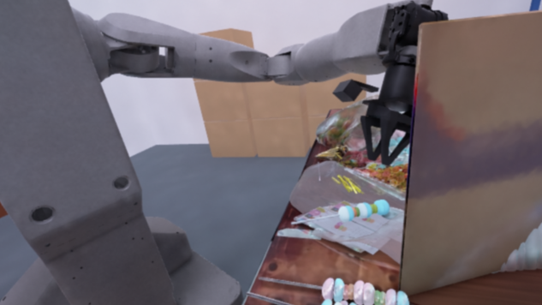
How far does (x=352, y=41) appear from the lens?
17.43 inches

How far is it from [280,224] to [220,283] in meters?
0.487

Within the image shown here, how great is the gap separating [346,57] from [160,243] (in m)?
0.808

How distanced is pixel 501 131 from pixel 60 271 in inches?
29.44

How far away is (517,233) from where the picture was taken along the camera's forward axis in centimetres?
26.8

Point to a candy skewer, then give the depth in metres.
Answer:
(349, 292), 0.278 metres

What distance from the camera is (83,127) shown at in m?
0.459

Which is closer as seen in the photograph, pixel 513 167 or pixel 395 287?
pixel 513 167

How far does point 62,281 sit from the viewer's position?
20.32 inches

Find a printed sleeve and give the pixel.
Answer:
(379, 220)

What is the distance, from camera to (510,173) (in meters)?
0.236

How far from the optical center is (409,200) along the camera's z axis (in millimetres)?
232

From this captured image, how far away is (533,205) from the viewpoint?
256 mm

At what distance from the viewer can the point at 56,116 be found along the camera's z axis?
1.418 ft

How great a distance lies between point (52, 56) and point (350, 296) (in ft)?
1.850

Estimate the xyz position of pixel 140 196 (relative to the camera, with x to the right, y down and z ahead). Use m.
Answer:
(-0.282, 0.098, 0.558)

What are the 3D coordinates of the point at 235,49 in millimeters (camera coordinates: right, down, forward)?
(-90, -282, 679)

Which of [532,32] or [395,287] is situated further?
[395,287]
